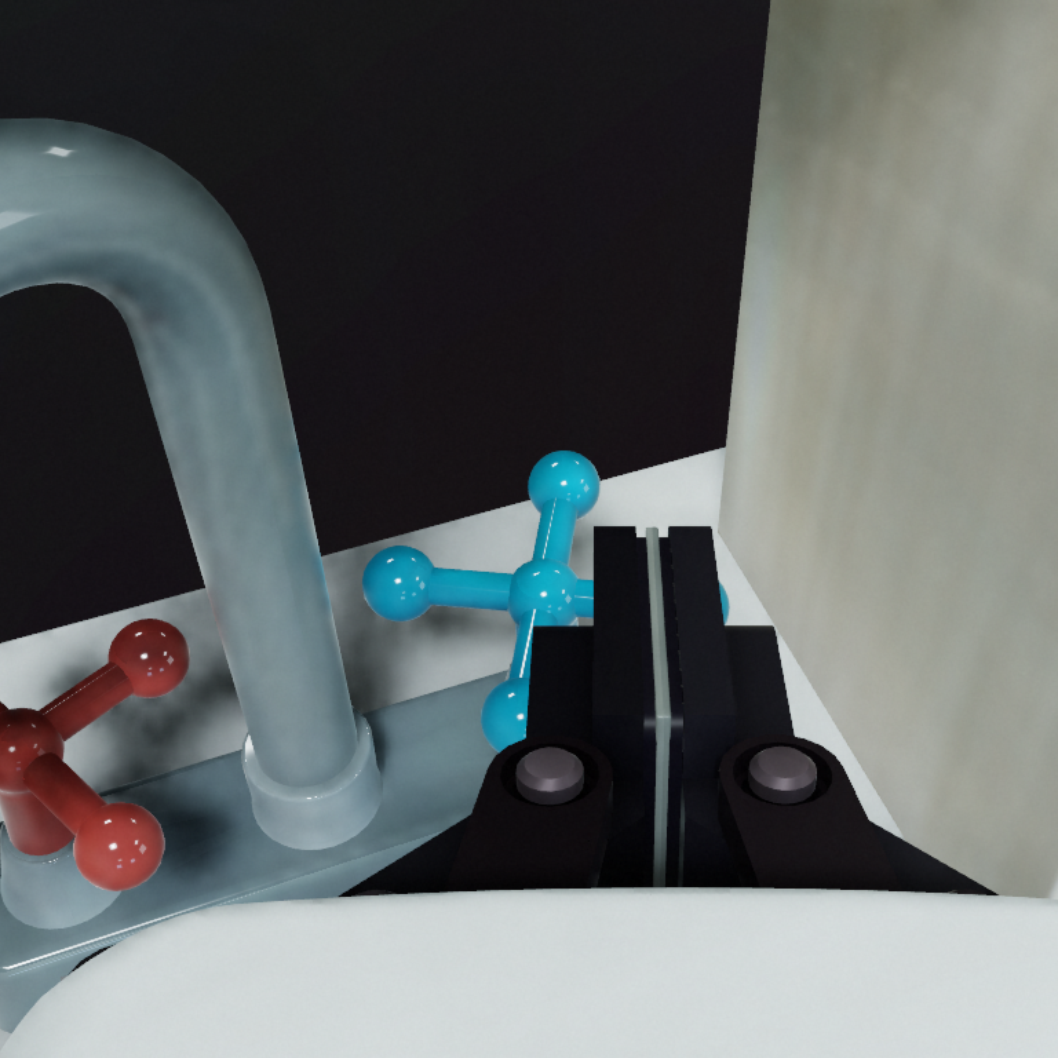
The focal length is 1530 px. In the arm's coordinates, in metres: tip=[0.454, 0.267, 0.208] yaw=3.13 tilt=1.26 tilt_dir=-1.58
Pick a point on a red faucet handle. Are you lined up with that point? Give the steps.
Red faucet handle: at (21, 785)
Where the gripper would land, going straight down: (624, 1056)
Gap right in the picture ~ -0.093 m
Gap up in the picture ~ 0.007 m
Picture right, in the arm's axes = (cos(yaw), sin(yaw)) = (cos(3.13), sin(3.13)) = (-1.000, 0.012)
Picture up, in the arm's axes = (-sin(yaw), cos(yaw)) = (-0.012, -1.000)
Move = gap right * picture right + gap up * picture up = -0.093 * (-1.000, 0.012) + 0.007 * (-0.012, -1.000) = (0.093, -0.008) m
New position = tip + move = (0.454, 0.267) + (0.093, -0.008) = (0.547, 0.259) m
Length of the move = sqrt(0.093**2 + (-0.008)**2) = 0.093 m
Lined up (within 0.02 m)? 0.093 >= 0.02, so no
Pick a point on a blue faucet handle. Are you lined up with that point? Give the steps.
Blue faucet handle: at (532, 594)
Where the gripper would land, going straight down: (624, 1056)
Gap right in the picture ~ -0.016 m
Gap up in the picture ~ 0.041 m
Picture right, in the arm's axes = (cos(yaw), sin(yaw)) = (cos(3.13), sin(3.13)) = (-1.000, 0.012)
Picture up, in the arm's axes = (-sin(yaw), cos(yaw)) = (-0.012, -1.000)
Move = gap right * picture right + gap up * picture up = -0.016 * (-1.000, 0.012) + 0.041 * (-0.012, -1.000) = (0.016, -0.041) m
New position = tip + move = (0.454, 0.267) + (0.016, -0.041) = (0.470, 0.226) m
Length of the move = sqrt(0.016**2 + (-0.041)**2) = 0.044 m
Lined up (within 0.02 m)? 0.044 >= 0.02, so no
